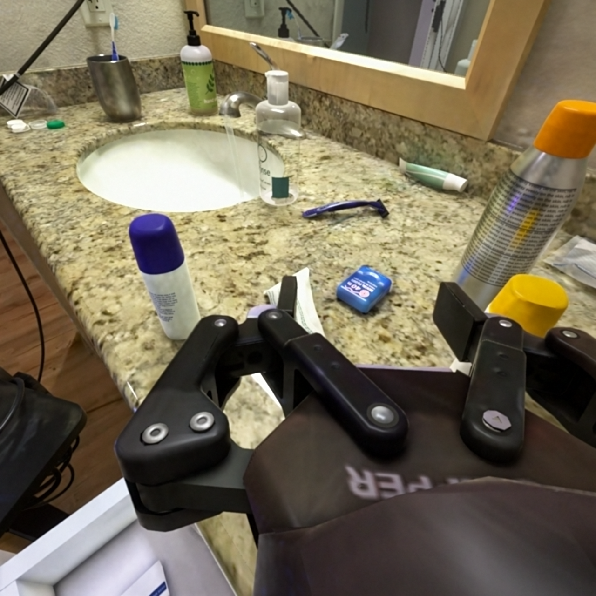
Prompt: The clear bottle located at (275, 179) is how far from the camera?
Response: 453 mm

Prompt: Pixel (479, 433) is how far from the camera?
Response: 70 mm

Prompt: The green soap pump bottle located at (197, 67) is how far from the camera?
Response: 704 mm

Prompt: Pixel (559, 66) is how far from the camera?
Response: 397 mm

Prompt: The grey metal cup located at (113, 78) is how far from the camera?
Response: 666 mm

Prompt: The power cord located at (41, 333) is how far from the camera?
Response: 970 mm

